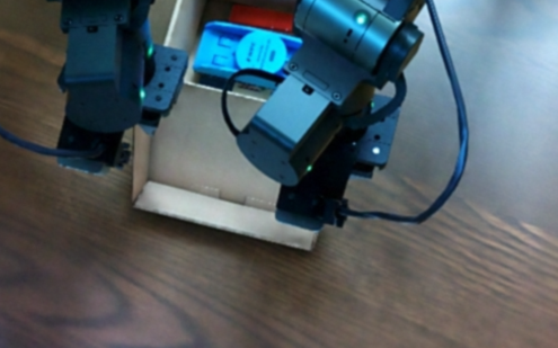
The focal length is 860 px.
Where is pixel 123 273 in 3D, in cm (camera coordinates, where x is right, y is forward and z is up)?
(-16.7, 92.8, -10.6)

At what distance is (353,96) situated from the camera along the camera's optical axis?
0.656 metres

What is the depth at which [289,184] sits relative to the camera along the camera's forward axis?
2.123 ft

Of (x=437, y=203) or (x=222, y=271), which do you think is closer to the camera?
(x=437, y=203)

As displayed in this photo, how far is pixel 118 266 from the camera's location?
3.052 ft

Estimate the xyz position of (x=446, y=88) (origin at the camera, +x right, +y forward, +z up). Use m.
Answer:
(0.184, 0.947, 0.094)

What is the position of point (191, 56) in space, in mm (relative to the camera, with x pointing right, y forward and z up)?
(-99, 969, 131)

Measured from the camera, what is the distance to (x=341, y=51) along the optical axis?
0.593 meters

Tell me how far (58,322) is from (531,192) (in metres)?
0.523

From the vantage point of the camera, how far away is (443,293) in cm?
90.5

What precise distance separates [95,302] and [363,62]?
0.473m

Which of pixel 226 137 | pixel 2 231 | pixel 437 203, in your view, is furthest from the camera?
pixel 2 231

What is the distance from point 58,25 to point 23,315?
329 millimetres

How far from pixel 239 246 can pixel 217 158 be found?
0.327ft

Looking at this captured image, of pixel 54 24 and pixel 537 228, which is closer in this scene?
pixel 537 228

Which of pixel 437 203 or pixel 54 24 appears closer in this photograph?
pixel 437 203

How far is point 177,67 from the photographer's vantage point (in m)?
0.769

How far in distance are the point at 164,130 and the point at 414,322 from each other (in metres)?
0.329

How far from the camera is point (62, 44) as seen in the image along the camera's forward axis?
98.3cm

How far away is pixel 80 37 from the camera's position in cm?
63.0

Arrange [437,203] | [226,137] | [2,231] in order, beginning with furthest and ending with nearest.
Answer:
1. [2,231]
2. [226,137]
3. [437,203]

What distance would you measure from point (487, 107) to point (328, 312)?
0.923ft

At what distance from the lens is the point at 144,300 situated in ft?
3.023
